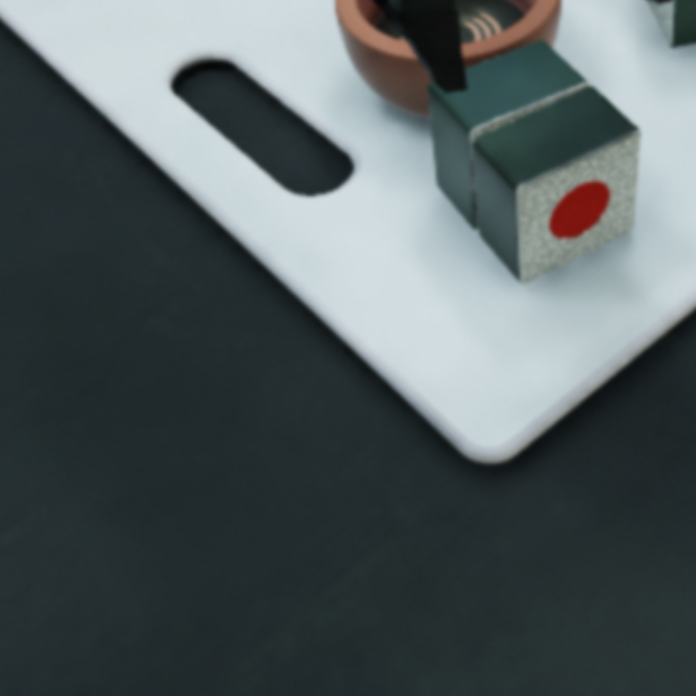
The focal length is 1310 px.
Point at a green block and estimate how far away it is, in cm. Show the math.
Location: (482, 103)
Edge pixels: (436, 179), (543, 41)
Size in pixels = √((543 − 436)² + (179 − 41)²) = 175 px
Physical size ≈ 4.8 cm
Distance = focal length × physical size / size in pixels = 1310 × 4.8 / 175 = 35.9 cm
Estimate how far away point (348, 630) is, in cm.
28.3
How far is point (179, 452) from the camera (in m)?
0.319
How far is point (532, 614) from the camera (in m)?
0.282
